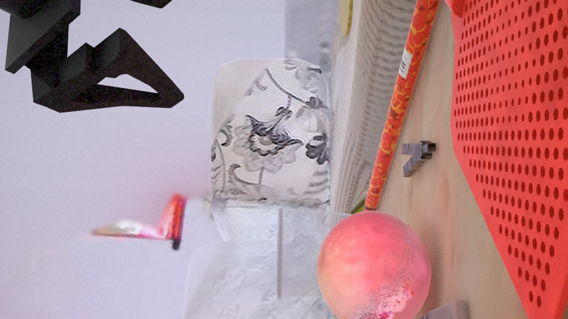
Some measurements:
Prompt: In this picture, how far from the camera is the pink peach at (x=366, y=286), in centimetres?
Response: 37.6 centimetres or so.

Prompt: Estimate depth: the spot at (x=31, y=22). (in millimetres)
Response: I'd say 377 millimetres.

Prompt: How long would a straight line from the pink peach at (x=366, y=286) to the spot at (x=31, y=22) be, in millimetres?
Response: Somewhere around 242 millimetres.

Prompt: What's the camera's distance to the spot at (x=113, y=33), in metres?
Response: Roughly 0.370 metres.

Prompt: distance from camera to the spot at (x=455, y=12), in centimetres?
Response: The camera is 31.7 centimetres from the spot at (x=455, y=12).

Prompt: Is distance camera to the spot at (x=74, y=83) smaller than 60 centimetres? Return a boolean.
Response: True

